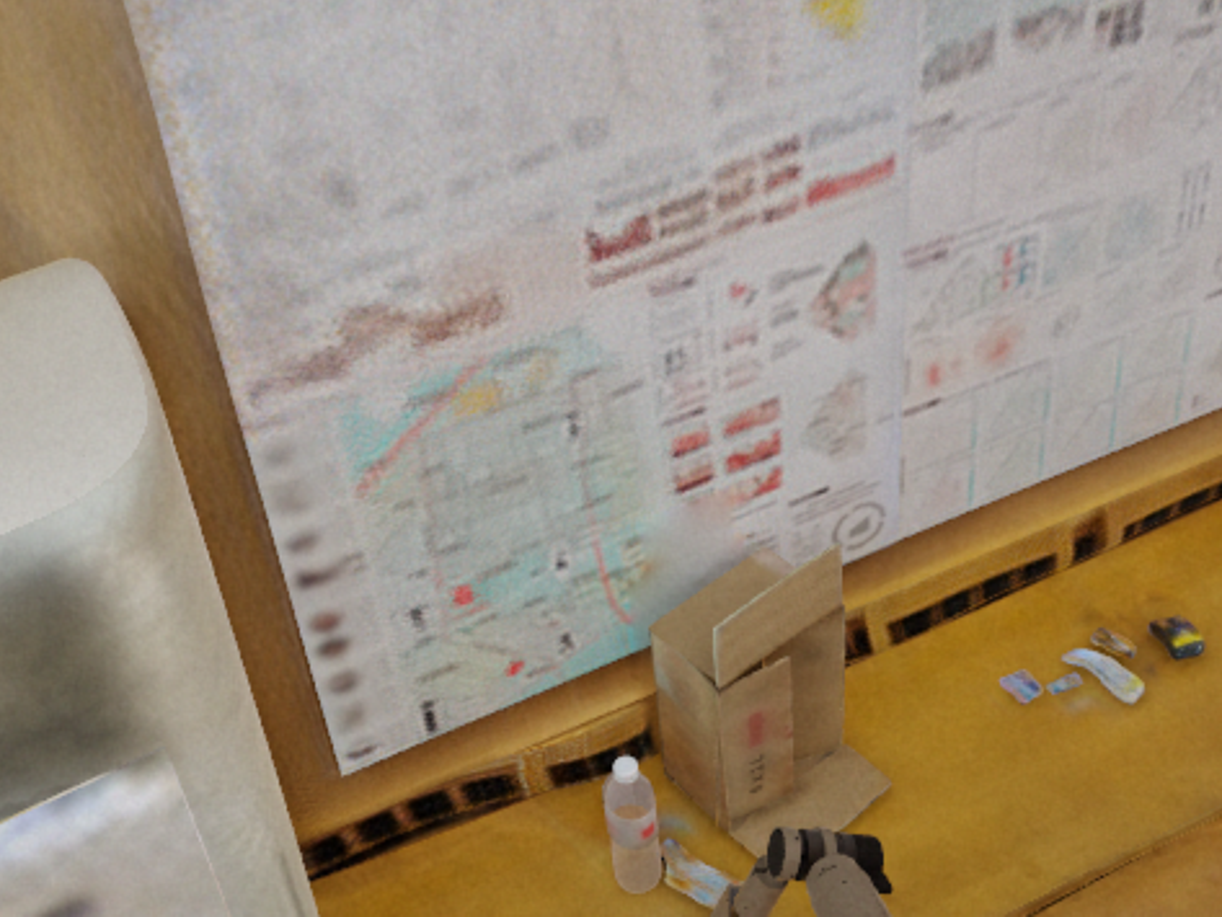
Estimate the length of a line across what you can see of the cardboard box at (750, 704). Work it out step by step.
Real size ≈ 25.6 cm
Endpoints: (659, 724), (844, 684)
Apparent size = √((844 − 659)² + (724 − 684)²) = 189 px
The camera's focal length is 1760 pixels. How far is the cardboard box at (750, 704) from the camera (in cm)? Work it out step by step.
Distance from the camera = focal length × real size / apparent size = 1760 × 25.6 / 189 = 238.4 cm
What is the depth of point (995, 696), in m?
2.522
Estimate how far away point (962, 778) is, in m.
2.416
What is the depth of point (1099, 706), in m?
2.496
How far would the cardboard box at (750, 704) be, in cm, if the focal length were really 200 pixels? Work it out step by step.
Distance from the camera = focal length × real size / apparent size = 200 × 25.6 / 189 = 27.1 cm
